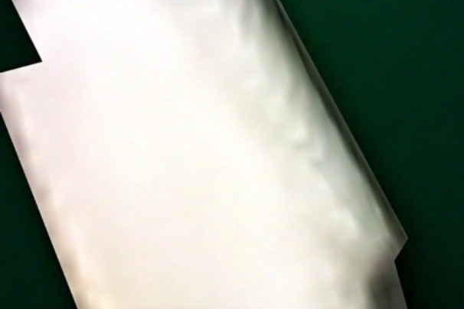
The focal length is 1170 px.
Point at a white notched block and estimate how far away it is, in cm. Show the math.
Position in the image: (233, 130)
Endpoints: (42, 218), (334, 102)
Span in pixels = sqrt((334 - 42)**2 + (218 - 102)**2) = 314 px
Actual span ~ 11.3 cm
Depth = focal length * actual span / span in pixels = 1170 * 11.3 / 314 = 42.1 cm
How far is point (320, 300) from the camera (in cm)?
41.1
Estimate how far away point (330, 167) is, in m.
0.421
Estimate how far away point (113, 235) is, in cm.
41.9
